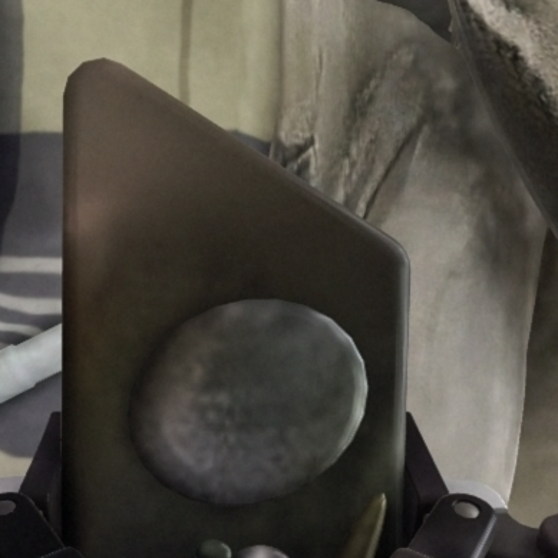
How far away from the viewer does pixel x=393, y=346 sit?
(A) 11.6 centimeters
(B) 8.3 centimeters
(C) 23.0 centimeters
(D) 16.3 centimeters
(D) 16.3 centimeters
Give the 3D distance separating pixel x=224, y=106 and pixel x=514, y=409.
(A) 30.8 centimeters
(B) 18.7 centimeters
(B) 18.7 centimeters
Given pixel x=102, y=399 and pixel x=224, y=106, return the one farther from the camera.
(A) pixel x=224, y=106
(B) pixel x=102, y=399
(A) pixel x=224, y=106
